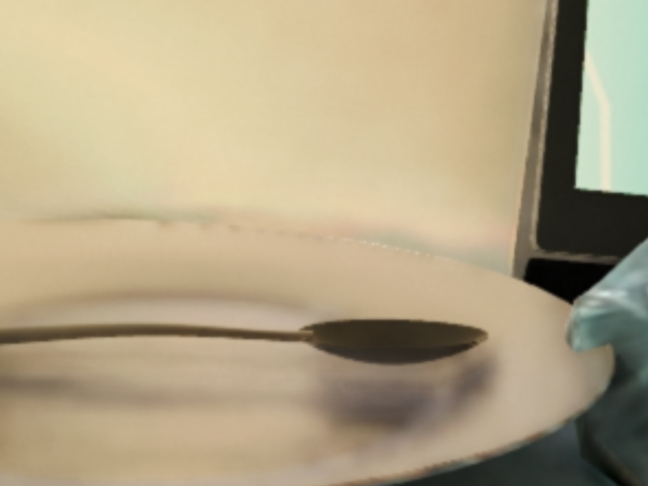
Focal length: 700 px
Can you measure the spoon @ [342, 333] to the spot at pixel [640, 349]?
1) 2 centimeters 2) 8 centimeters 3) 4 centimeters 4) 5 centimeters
2

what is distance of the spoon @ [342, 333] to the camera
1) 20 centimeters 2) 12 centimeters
1

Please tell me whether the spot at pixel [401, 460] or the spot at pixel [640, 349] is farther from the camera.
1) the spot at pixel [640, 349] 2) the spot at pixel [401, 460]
1

